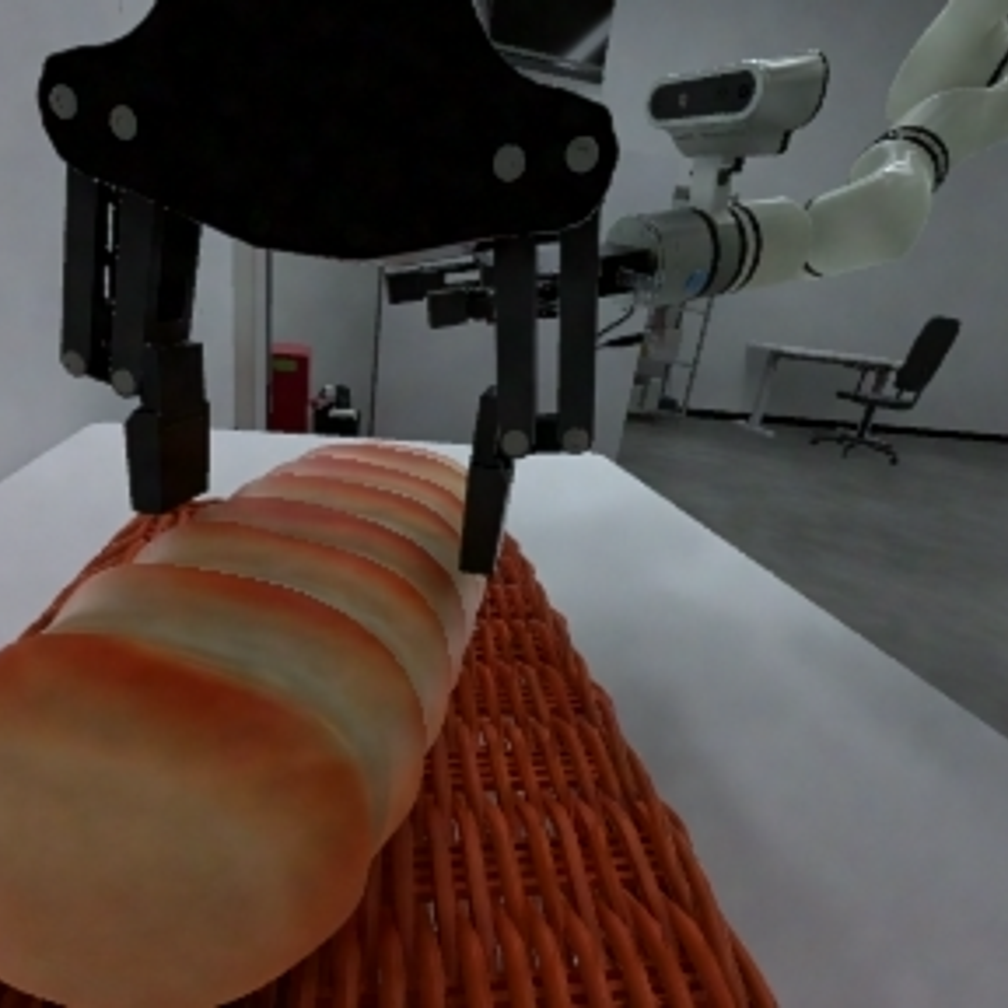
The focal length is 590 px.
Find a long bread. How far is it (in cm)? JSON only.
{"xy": [215, 754], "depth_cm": 6.3}
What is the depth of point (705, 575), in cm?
45.6
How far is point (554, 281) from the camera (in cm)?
31.1
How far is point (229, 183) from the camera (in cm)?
9.2
